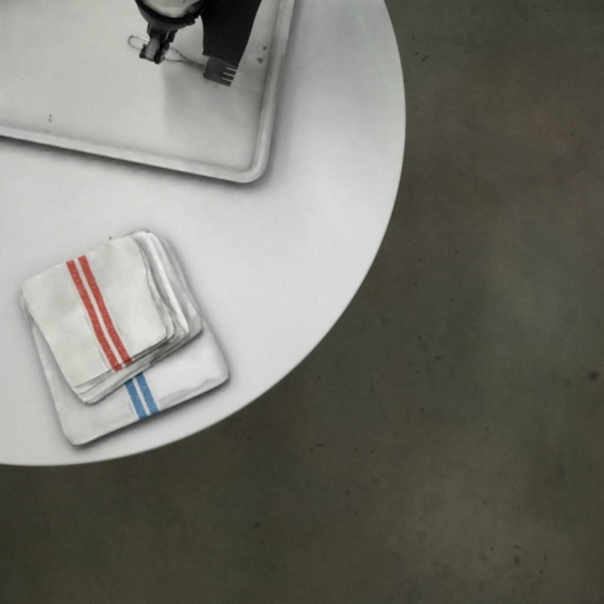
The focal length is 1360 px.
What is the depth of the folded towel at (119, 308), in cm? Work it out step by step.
Real size ≈ 17.4 cm
Edge pixels: (49, 346), (177, 278)
Size in pixels = √((177 - 49)² + (346 - 278)²) = 145 px
Distance from the camera = focal length · real size / size in pixels = 1360 · 17.4 / 145 = 163.2 cm
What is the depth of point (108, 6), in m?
1.730
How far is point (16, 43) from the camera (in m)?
1.709
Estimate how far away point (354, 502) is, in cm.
238.2
